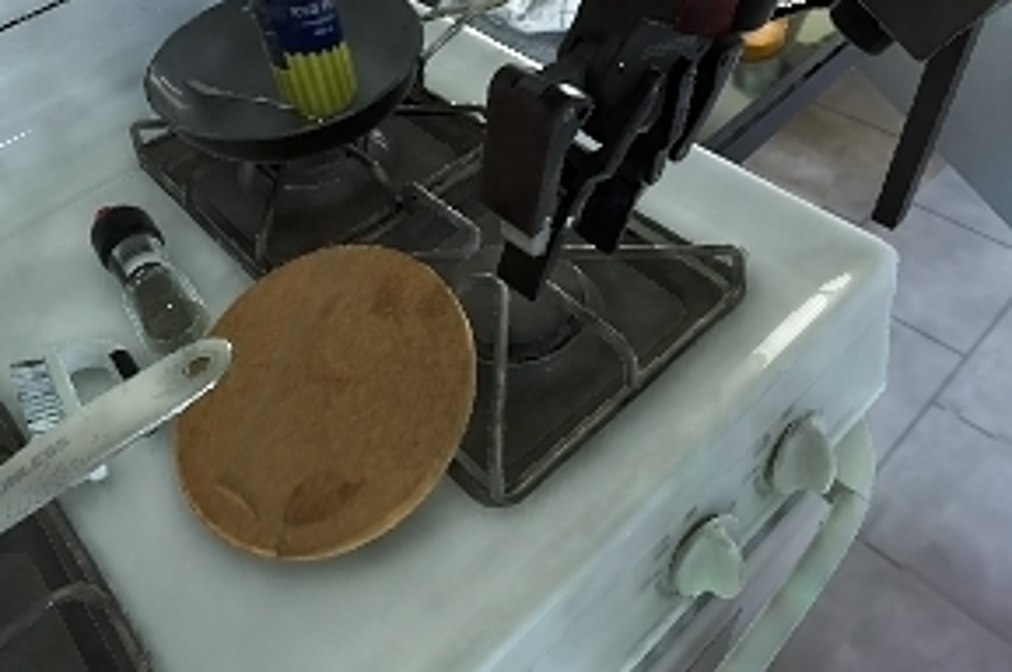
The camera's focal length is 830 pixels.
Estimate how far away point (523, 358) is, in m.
0.512
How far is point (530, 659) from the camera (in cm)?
39.1
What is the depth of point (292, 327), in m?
0.479
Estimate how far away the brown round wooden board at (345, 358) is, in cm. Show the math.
True size ≈ 18.0 cm
Edge pixels: (267, 559), (388, 248)
Size in the image = √((388 - 267)² + (559 - 248)²) = 334 px
Depth = focal length × true size / size in the image = 830 × 18.0 / 334 = 44.7 cm
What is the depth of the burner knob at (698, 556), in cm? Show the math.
True size ≈ 3.6 cm
Edge pixels: (673, 556), (742, 556)
Size in the image = 742 - 673 = 69 px
Depth = focal length × true size / size in the image = 830 × 3.6 / 69 = 43.3 cm
